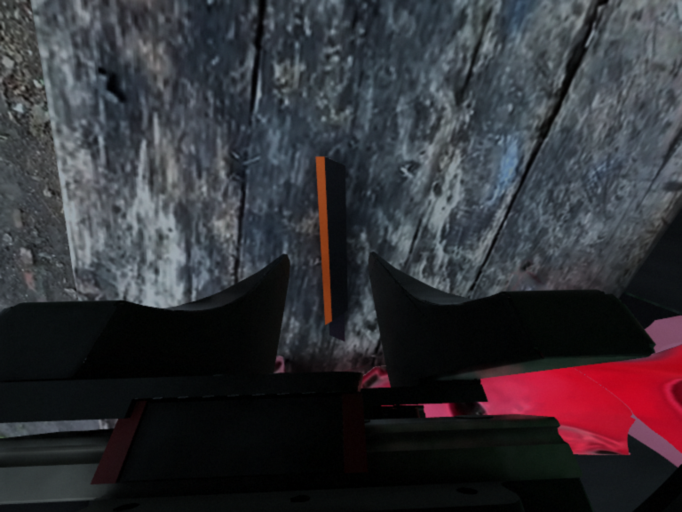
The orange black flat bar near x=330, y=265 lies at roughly 17cm from the camera.
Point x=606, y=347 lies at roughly 3cm from the camera.
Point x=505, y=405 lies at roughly 18cm from the camera.
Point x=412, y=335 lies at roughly 8cm from the camera.
